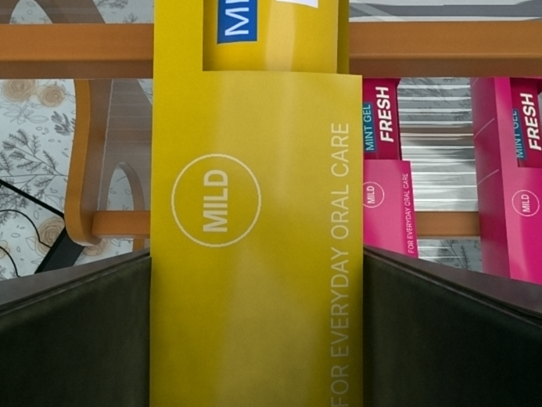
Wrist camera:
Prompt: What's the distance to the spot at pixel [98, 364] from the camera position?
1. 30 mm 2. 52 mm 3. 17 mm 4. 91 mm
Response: 2.

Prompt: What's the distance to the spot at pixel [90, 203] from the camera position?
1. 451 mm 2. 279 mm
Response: 2.

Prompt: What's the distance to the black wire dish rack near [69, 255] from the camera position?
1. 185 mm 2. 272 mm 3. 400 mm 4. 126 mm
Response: 3.

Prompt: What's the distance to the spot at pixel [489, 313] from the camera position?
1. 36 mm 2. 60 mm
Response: 1.

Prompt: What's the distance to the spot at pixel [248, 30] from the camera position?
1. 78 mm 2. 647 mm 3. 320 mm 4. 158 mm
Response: 1.

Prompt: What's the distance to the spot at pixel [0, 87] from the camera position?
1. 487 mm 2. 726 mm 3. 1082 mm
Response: 1.

